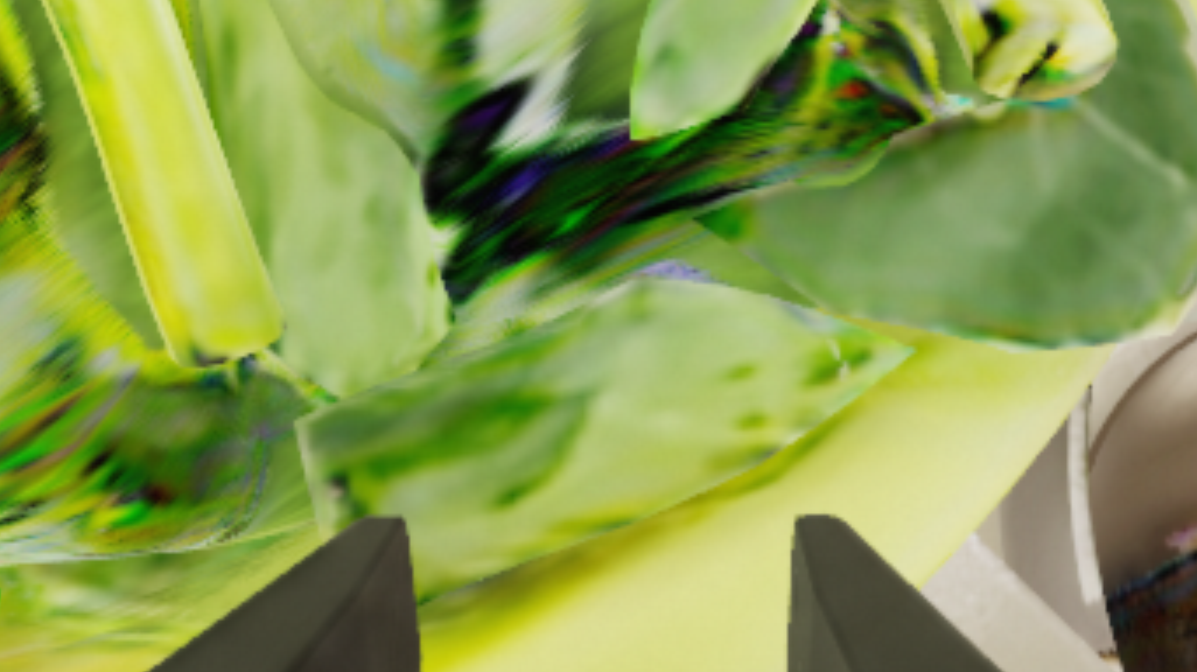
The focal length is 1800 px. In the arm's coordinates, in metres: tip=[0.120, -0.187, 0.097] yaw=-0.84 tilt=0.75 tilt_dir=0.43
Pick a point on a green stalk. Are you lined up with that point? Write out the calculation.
Green stalk: at (148, 117)
Going straight down, the gripper lands at: (444, 632)
Error right in the picture ≈ -0.030 m
Error up in the picture ≈ 0.046 m
Picture right, in the arm's axes = (cos(yaw), sin(yaw)) = (cos(-0.84), sin(-0.84)) = (0.667, -0.745)
Picture up, in the arm's axes = (-sin(yaw), cos(yaw)) = (0.745, 0.667)
Move = error right * picture right + error up * picture up = -0.030 * (0.667, -0.745) + 0.046 * (0.745, 0.667) = (0.014, 0.053) m
Target = tip + move = (0.120, -0.187) + (0.014, 0.053) = (0.134, -0.134) m
Length of the move = sqrt(0.014^2 + 0.053^2) = 0.055 m
Lined up (within 0.02 m)? 0.055 >= 0.02, so no
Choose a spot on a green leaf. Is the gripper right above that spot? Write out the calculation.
Green leaf: at (1051, 271)
Going straight down, the gripper lands at: (444, 632)
Error right in the picture ≈ 0.055 m
Error up in the picture ≈ 0.035 m
Picture right, in the arm's axes = (cos(yaw), sin(yaw)) = (cos(-0.84), sin(-0.84)) = (0.667, -0.745)
Picture up, in the arm's axes = (-sin(yaw), cos(yaw)) = (0.745, 0.667)
Move = error right * picture right + error up * picture up = 0.055 * (0.667, -0.745) + 0.035 * (0.745, 0.667) = (0.063, -0.018) m
Target = tip + move = (0.120, -0.187) + (0.063, -0.018) = (0.183, -0.205) m
Length of the move = sqrt(0.063^2 + (-0.018)^2) = 0.066 m
Lined up (within 0.02 m)? 0.066 >= 0.02, so no
